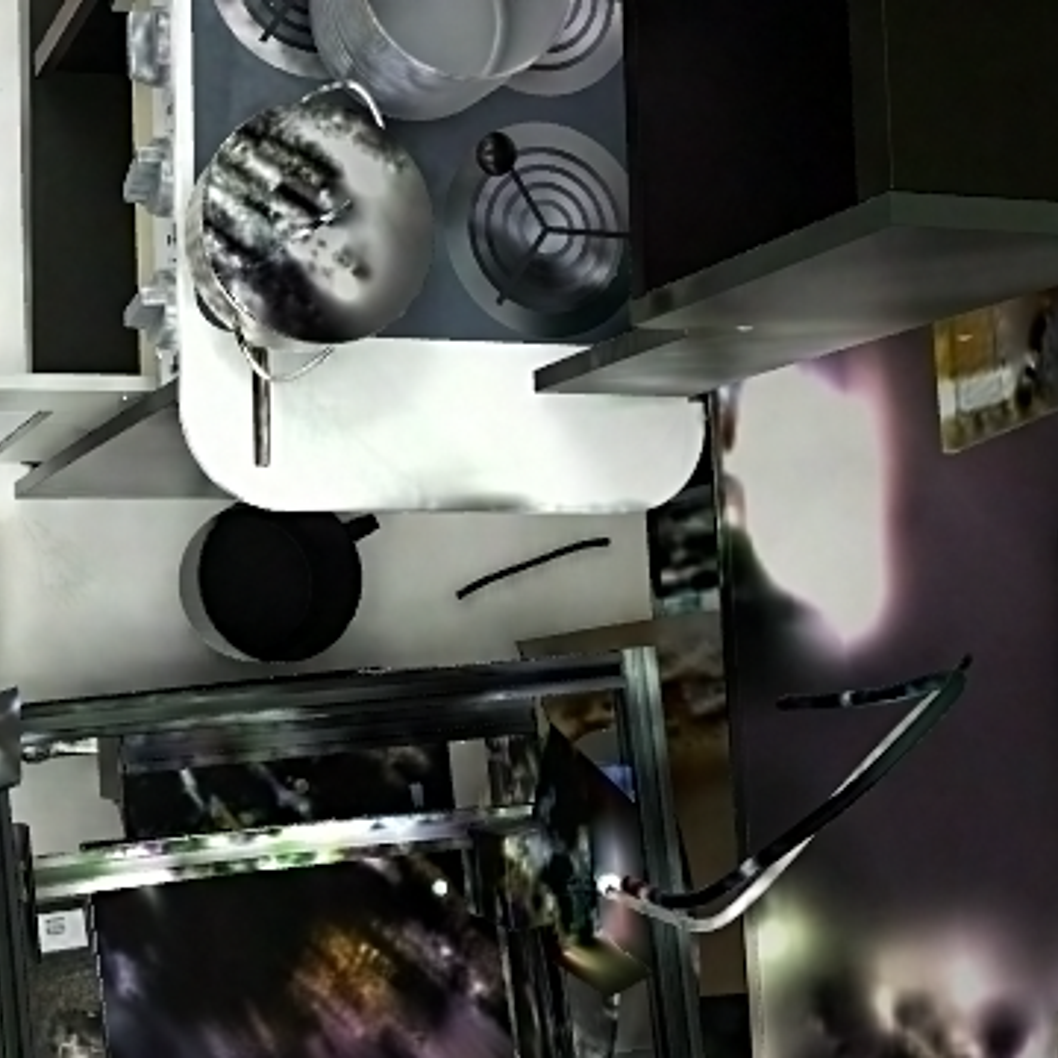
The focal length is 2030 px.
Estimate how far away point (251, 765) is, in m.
1.147
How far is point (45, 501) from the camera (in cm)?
152.9
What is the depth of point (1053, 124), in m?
0.726
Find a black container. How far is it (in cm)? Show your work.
Location: (312, 595)
Opposite edges: (179, 573), (361, 593)
Apparent size = sqrt((361 - 179)^2 + (593 - 573)^2) = 183 px
Real size ≈ 13.6 cm
Depth = focal length * real size / apparent size = 2030 * 13.6 / 183 = 150.9 cm
